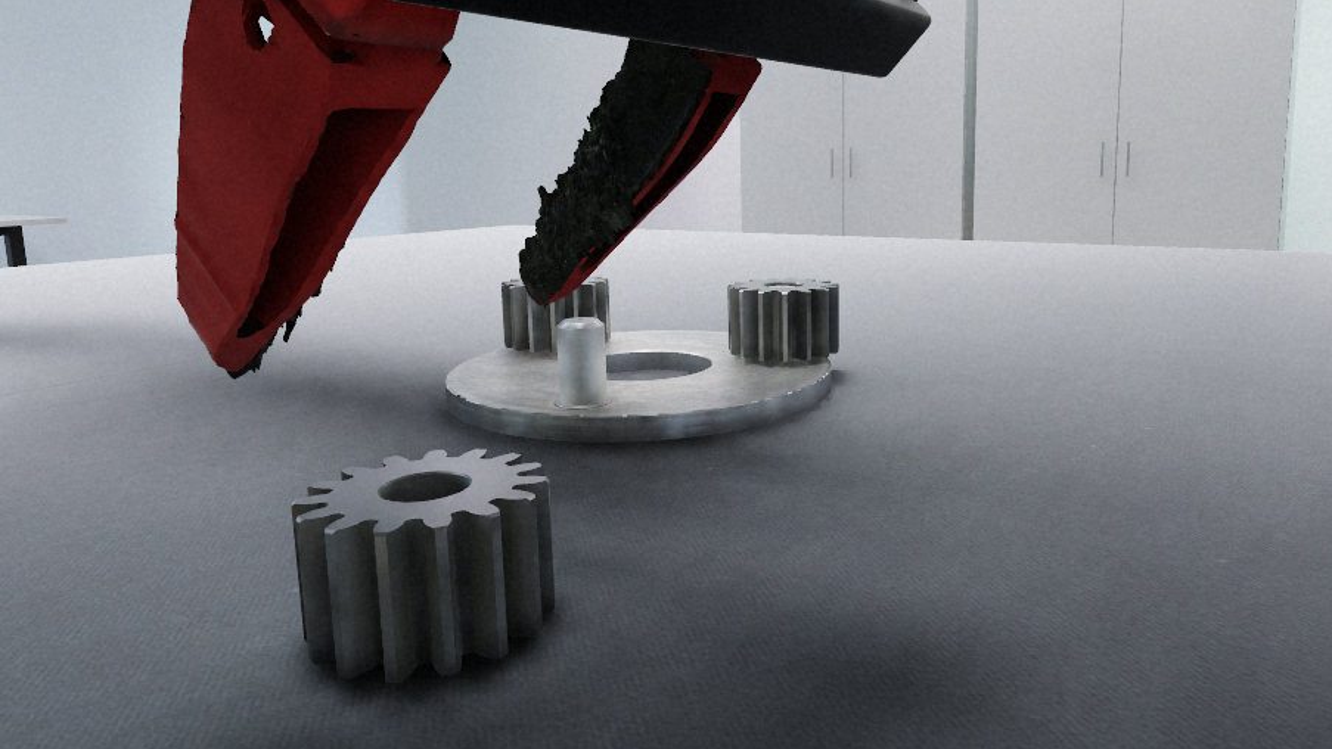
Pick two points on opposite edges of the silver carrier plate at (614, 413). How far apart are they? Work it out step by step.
Real span ≈ 13.2 cm
Opposite edges: (445, 379), (830, 379)
Apparent span = 830 - 445 = 385 px
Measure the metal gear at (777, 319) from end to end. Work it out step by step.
Real span ≈ 4.1 cm
Opposite edges: (728, 319), (839, 319)
Apparent span = 839 - 728 = 111 px
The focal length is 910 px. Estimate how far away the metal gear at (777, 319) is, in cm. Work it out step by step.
Depth = focal length · real span / apparent span = 910 · 4.1 / 111 = 33.6 cm
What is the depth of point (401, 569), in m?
0.144
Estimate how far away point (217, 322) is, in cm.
12.3
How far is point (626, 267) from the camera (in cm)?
72.3
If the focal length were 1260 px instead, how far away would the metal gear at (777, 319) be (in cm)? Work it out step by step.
Depth = focal length · real span / apparent span = 1260 · 4.1 / 111 = 46.5 cm
